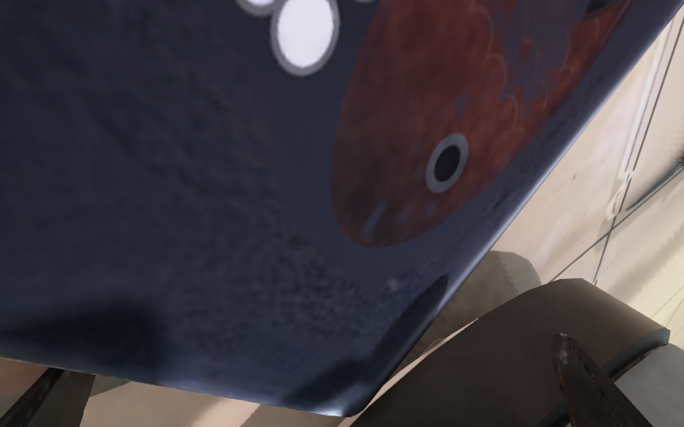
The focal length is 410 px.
> Tell me how far into the scene the spot at column 372, row 267 sits, measured from the camera. In centimetres, please. Number only.
10.5
> How far away from the viewer does the spot at column 26, row 361 sit? In centimetres, please. Number only.
6.8
> Is the spot at column 328, row 369 more remote from the camera than the spot at column 578, row 393? (yes/no)
yes
> does the spot at column 302, row 394 sit further than 5.2cm away from the lens
(yes/no)
yes
> How much distance separates the camera from the spot at column 125, row 173? In centimetres, please. Number only.
6.4
> what is distance of the spot at column 305, row 265 to the camera
In centimetres, please. Number only.
9.2
